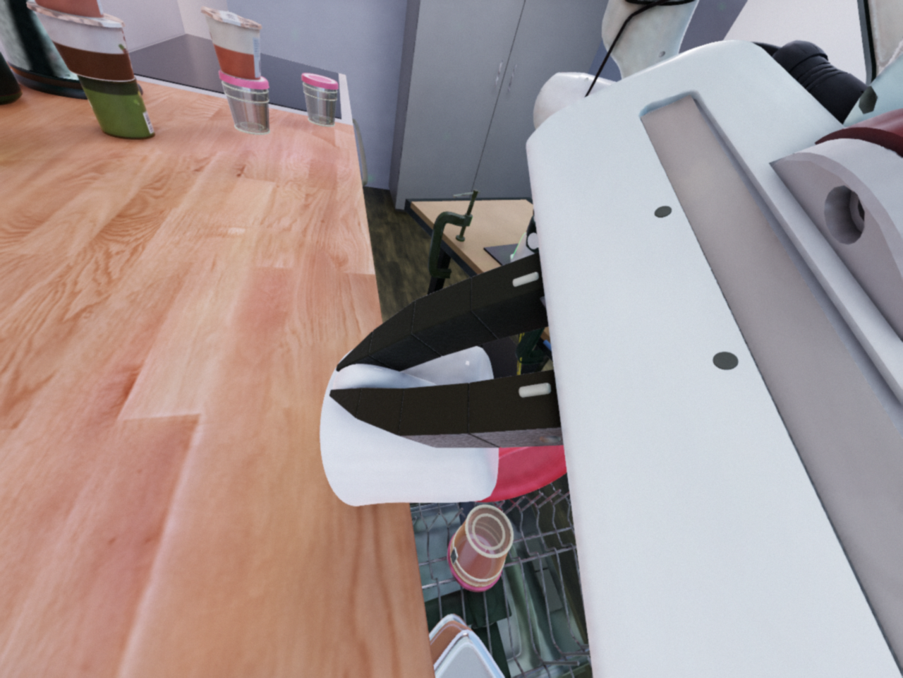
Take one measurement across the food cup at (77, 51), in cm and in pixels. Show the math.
Real size ≈ 7.7 cm
Opposite edges: (74, 73), (84, 17)
Size in pixels = √((84 - 74)² + (73 - 17)²) = 57 px
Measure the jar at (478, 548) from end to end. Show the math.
Real size ≈ 11.3 cm
Opposite edges: (464, 587), (494, 506)
Size in pixels = √((494 - 464)² + (587 - 506)²) = 86 px
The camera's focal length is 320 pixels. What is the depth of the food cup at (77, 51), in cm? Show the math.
Depth = focal length · real size / size in pixels = 320 · 7.7 / 57 = 43.2 cm
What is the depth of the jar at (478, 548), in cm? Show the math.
Depth = focal length · real size / size in pixels = 320 · 11.3 / 86 = 42.0 cm
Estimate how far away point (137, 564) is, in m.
0.179
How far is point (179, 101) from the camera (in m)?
0.684
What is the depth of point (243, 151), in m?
0.588
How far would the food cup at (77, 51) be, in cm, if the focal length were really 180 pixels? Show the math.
Depth = focal length · real size / size in pixels = 180 · 7.7 / 57 = 24.3 cm
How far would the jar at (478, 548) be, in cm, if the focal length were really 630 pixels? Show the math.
Depth = focal length · real size / size in pixels = 630 · 11.3 / 86 = 82.8 cm
